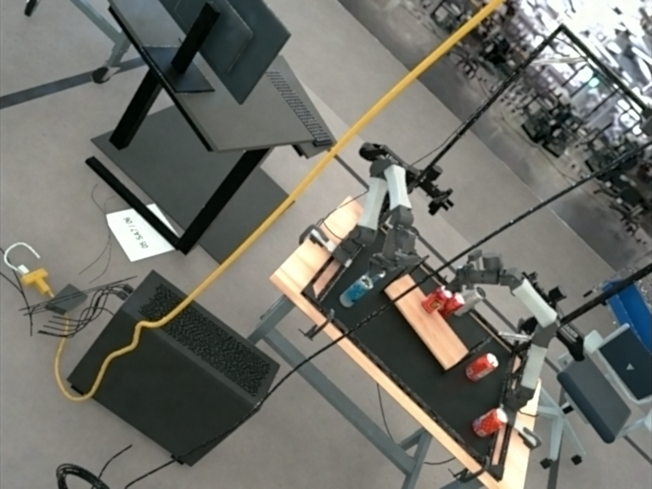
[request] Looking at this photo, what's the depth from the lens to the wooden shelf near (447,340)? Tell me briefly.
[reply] It's roughly 255cm from the lens.
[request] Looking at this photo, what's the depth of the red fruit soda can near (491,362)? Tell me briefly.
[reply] It's roughly 250cm from the lens.
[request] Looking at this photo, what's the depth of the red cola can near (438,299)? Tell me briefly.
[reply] It's roughly 252cm from the lens.
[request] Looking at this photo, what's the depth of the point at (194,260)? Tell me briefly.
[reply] It's roughly 323cm from the lens.
